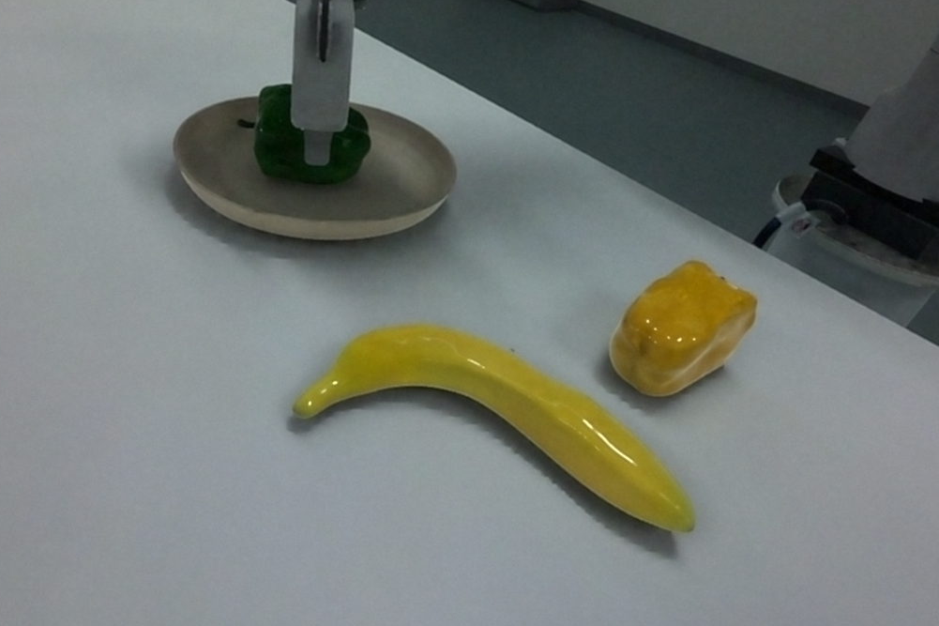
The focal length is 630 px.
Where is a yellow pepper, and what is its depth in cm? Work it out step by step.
Location: (705, 315)
Opposite edges: (636, 388), (720, 276)
Span in pixels = sqrt((720 - 636)^2 + (388 - 276)^2) = 140 px
Physical span ≈ 8.9 cm
Depth = focal length * physical span / span in pixels = 630 * 8.9 / 140 = 40.0 cm
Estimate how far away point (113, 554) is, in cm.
25.7
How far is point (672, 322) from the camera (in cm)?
36.5
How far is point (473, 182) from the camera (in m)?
0.576
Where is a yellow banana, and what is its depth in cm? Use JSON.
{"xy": [515, 395], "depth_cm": 32.7}
